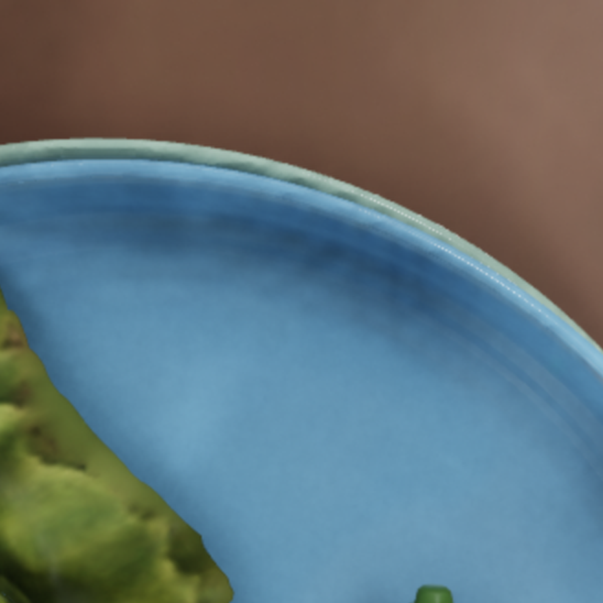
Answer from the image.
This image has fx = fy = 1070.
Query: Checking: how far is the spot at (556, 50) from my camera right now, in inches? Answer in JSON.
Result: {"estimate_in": 7.2}
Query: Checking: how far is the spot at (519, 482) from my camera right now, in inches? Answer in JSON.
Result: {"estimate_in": 6.6}
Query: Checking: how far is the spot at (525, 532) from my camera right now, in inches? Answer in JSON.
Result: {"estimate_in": 6.6}
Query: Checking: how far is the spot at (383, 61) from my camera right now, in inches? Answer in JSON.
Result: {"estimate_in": 7.4}
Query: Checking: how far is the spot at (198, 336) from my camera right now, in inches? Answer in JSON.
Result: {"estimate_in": 6.8}
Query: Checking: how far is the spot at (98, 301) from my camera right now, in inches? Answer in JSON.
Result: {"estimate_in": 6.8}
